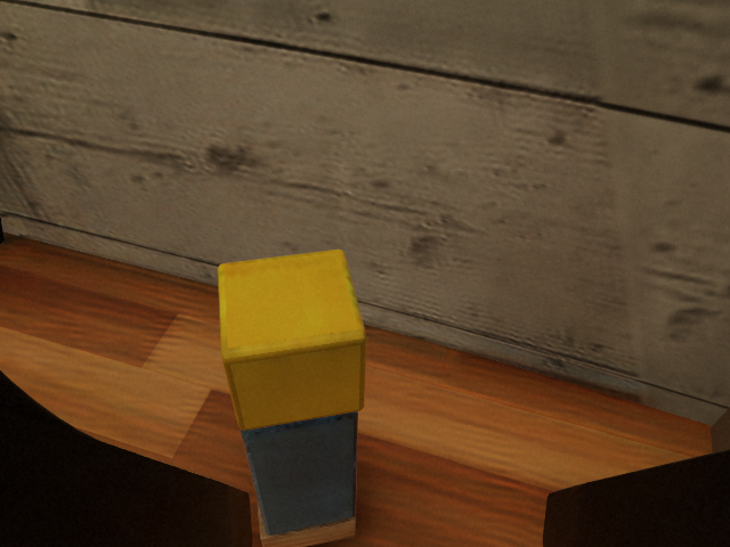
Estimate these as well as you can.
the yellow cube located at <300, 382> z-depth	0.13 meters
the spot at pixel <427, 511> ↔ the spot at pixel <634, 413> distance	0.09 meters
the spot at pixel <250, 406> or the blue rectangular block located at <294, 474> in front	The spot at pixel <250, 406>
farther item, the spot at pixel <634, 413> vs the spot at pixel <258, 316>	The spot at pixel <634, 413>
